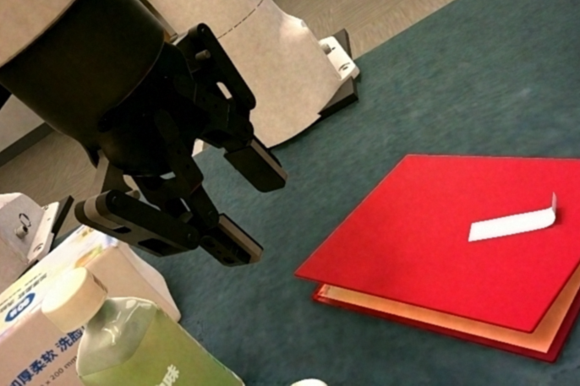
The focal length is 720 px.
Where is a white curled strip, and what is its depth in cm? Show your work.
Location: (520, 225)
Edge pixels: (468, 240), (556, 206)
Size in pixels = √((556 − 468)² + (240 − 206)²) = 94 px
Physical size ≈ 6.4 cm
Distance from the camera = focal length × physical size / size in pixels = 720 × 6.4 / 94 = 49.0 cm
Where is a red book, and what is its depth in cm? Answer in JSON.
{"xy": [433, 217], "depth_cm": 53.8}
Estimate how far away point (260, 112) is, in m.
0.82
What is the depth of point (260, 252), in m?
0.40
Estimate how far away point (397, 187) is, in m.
0.60
